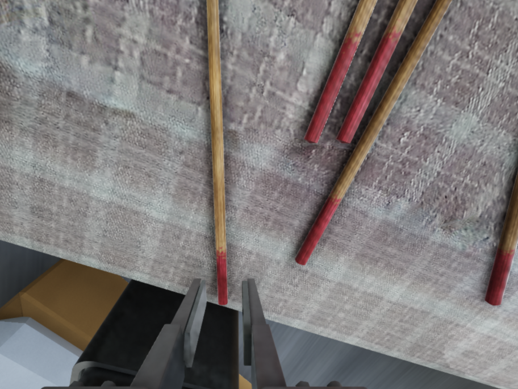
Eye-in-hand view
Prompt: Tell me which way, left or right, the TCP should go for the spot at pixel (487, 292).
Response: Hmm, right.

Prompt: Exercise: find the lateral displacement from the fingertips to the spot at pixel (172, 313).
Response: 2.8 inches to the left.

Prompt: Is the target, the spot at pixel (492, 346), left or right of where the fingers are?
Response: I'd say right.

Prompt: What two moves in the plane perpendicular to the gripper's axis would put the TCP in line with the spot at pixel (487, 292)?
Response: Go 7.0 inches to the right and 0.5 inches down.

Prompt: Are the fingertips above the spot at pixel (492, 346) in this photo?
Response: Yes.

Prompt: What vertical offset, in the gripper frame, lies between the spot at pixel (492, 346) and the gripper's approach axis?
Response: Estimate: 2.5 inches down.

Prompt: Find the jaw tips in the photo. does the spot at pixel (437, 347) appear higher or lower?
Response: In the photo, the spot at pixel (437, 347) appears lower than the jaw tips.

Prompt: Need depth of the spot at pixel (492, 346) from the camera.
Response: 6.5 inches, roughly.

